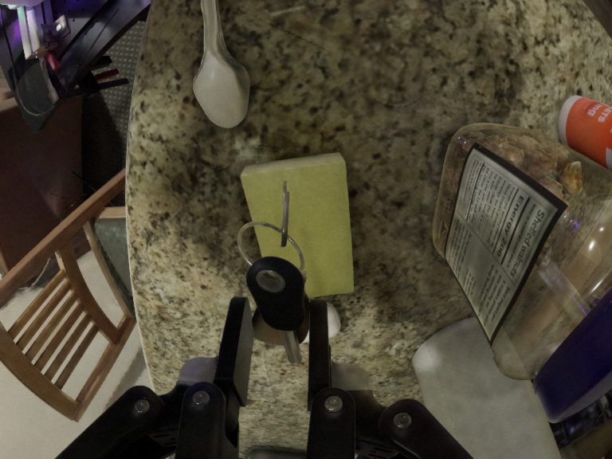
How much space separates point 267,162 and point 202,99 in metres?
0.062

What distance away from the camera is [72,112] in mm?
848

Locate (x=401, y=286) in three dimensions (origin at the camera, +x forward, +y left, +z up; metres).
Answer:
(0.259, -0.091, -0.054)

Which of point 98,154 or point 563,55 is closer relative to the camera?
point 563,55

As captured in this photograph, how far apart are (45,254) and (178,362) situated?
1.565 feet

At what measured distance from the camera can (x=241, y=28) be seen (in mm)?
144

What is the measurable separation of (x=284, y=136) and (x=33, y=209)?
1226 millimetres

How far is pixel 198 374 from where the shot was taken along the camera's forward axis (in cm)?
7.6

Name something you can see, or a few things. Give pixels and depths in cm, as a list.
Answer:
- wooden chair (91, 212): 64.7 cm
- white spoon (223, 103): 16.0 cm
- keys (287, 319): 9.6 cm

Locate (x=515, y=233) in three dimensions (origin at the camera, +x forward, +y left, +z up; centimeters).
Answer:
(11.1, -9.9, -0.2)

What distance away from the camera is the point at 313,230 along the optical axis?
20.0 centimetres

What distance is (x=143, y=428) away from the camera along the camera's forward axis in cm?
5.5

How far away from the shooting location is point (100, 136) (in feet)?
3.557

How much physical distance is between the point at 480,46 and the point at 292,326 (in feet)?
0.686

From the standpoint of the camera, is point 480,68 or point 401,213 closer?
point 480,68

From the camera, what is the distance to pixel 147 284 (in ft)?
0.854

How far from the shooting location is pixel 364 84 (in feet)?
0.540

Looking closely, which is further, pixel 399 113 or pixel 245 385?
pixel 399 113
